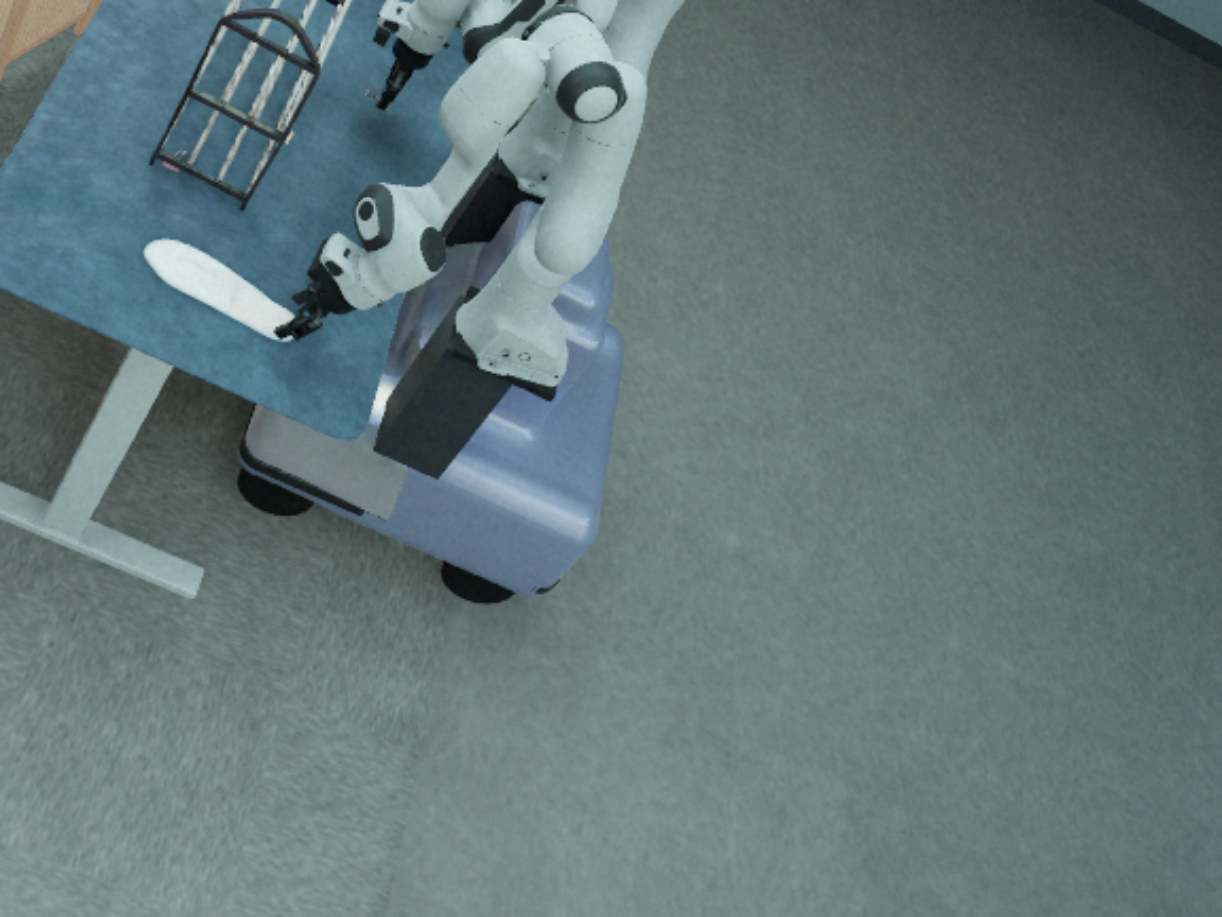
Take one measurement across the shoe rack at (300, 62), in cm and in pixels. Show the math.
Physical size ≈ 18.3 cm
Opposite edges: (223, 12), (324, 63)
Apparent size = sqrt((324 - 223)^2 + (63 - 12)^2) = 113 px
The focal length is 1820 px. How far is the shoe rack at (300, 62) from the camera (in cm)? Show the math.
Distance from the camera = focal length * physical size / apparent size = 1820 * 18.3 / 113 = 294.7 cm
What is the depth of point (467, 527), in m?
3.663
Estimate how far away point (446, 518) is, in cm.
365.6
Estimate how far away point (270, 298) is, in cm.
313.8
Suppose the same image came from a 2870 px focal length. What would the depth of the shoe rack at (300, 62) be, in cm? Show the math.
Distance from the camera = focal length * physical size / apparent size = 2870 * 18.3 / 113 = 464.8 cm
